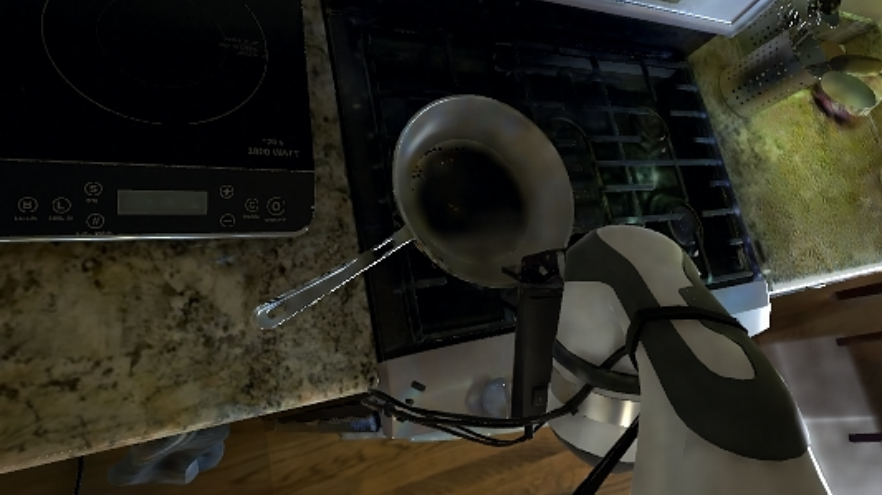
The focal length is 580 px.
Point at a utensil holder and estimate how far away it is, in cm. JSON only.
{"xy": [776, 91], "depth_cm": 119.5}
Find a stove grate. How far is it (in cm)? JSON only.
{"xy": [684, 85], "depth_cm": 117.1}
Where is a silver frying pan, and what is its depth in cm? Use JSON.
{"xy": [450, 176], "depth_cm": 79.6}
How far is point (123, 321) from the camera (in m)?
0.569
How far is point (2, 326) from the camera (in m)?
0.521
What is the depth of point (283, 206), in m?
0.639
